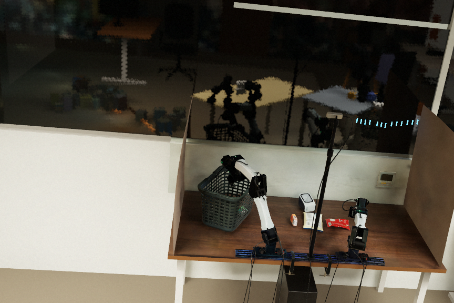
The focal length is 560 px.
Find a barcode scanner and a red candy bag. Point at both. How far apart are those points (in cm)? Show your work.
Barcode scanner: at (305, 199), depth ≈ 393.5 cm
Red candy bag: at (330, 221), depth ≈ 374.4 cm
Gap across the image ≈ 20.8 cm
Depth gap = 393.5 - 374.4 = 19.1 cm
Total distance = √(gap across the image² + depth gap²) = √(20.8² + 19.1²) = 28.2 cm
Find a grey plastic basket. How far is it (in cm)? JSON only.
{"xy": [229, 220], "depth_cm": 344.5}
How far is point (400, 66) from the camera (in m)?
3.755
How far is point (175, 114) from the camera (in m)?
3.781
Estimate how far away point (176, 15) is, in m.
3.523
